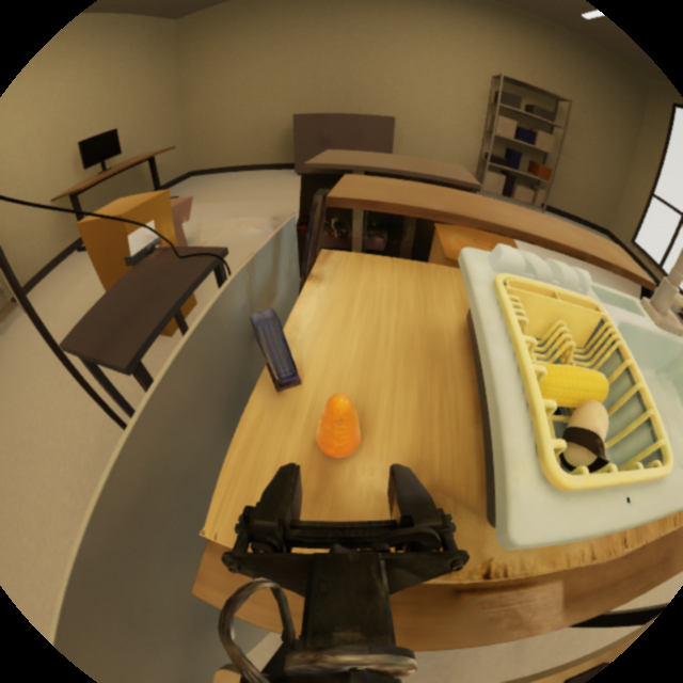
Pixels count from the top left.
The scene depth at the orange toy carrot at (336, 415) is 170 mm.
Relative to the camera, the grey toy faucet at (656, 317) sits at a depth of 196 mm.
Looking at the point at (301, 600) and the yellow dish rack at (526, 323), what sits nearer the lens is the point at (301, 600).
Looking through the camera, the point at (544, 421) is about 120 mm away.
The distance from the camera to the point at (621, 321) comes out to 196 mm.
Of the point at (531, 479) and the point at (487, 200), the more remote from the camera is the point at (487, 200).
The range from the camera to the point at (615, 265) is 308 mm.
